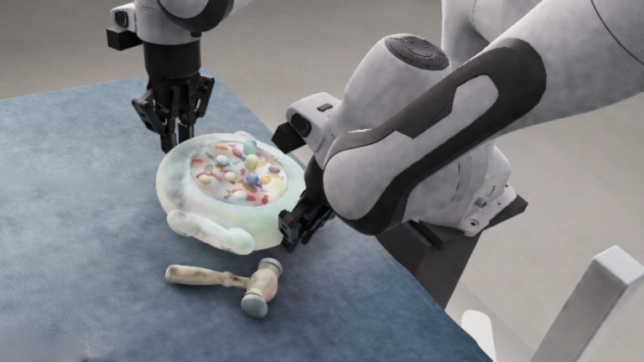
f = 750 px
Of the point at (464, 70) and the beige toy at (270, 267), the more remote from the camera is the beige toy at (270, 267).
In the depth comparison of the point at (78, 325) and the point at (555, 352), the closer one is the point at (78, 325).
Checking the point at (553, 346) against the point at (132, 281), the one with less depth is the point at (132, 281).
Along the camera's viewing axis, the point at (153, 209) is 101 cm out.
The point at (356, 269) sits 101 cm from the camera.
In the real scene, the beige toy at (270, 267) and the point at (553, 346) are separated by 53 cm, point to point.
The segment joining the point at (132, 281) and the point at (153, 209) has a length of 14 cm.
